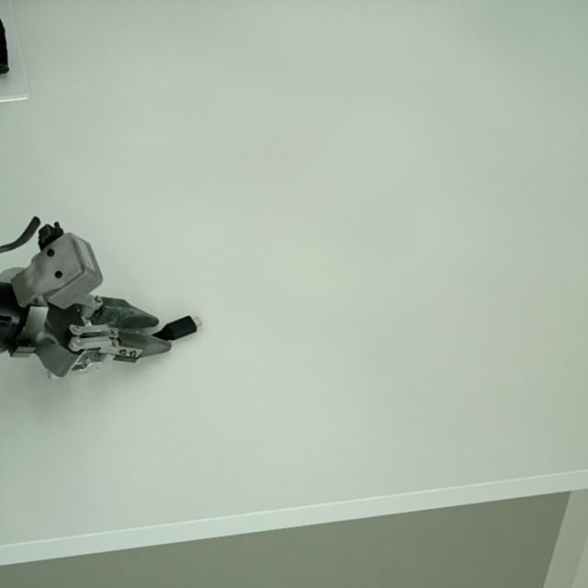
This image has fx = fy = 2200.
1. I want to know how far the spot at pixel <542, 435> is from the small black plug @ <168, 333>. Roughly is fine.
0.3m
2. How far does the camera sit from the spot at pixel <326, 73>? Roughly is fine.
1.9m
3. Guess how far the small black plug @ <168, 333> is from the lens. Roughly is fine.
1.7m
